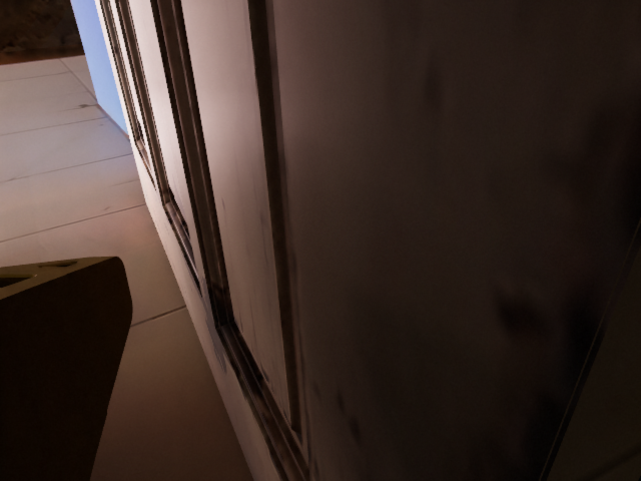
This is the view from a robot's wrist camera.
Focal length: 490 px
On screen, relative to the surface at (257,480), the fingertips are higher.
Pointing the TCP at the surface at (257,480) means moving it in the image down.
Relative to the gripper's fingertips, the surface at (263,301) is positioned 1.4 inches to the left, 3.2 inches down and 4.2 inches forward.
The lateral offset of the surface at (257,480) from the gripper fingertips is 2.3 inches to the left.
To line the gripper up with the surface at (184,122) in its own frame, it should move 3.5 inches to the left and 0.9 inches down.
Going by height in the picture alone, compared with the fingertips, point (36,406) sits lower.
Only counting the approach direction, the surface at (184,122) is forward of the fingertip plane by 8.0 inches.
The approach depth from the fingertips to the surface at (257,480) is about 6.4 inches.
